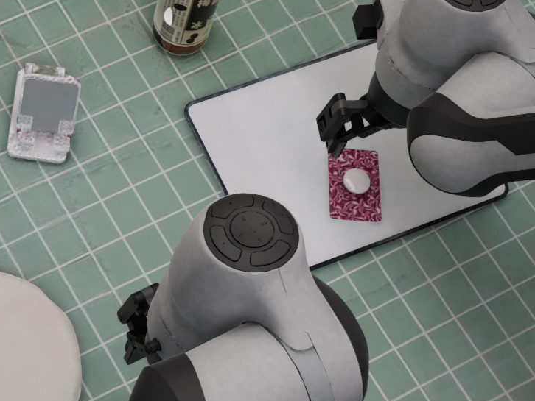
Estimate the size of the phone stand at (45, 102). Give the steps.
True span: about 10.6 cm
Edges: (37, 161), (51, 66)
Span in the image = sqrt((51 - 37)^2 + (161 - 66)^2) = 96 px
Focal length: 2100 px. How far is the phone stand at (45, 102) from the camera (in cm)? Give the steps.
Depth = focal length * true span / span in the image = 2100 * 10.6 / 96 = 231.9 cm
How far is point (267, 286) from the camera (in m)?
1.482
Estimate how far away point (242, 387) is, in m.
1.465
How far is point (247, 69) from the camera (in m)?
2.293
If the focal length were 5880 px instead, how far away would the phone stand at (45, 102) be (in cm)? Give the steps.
Depth = focal length * true span / span in the image = 5880 * 10.6 / 96 = 649.2 cm
